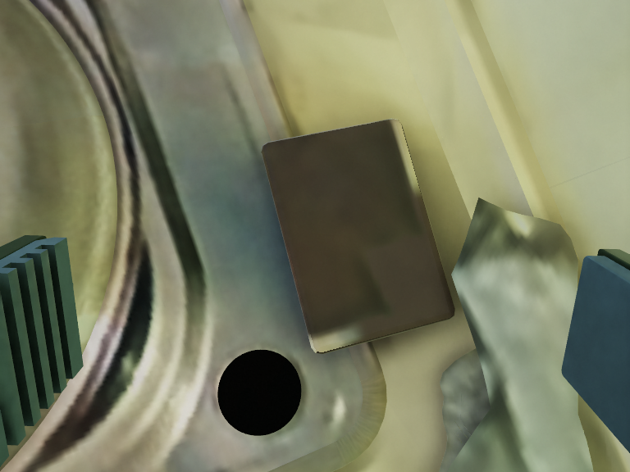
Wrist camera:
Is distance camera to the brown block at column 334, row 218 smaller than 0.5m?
Yes.

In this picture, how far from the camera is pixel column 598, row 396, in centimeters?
7.5cm.

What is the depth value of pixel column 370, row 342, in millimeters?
235mm.

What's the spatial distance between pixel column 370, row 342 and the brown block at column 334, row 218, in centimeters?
6.6cm.

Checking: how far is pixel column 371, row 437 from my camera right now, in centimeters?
22.9cm.

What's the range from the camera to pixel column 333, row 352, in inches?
9.2in.

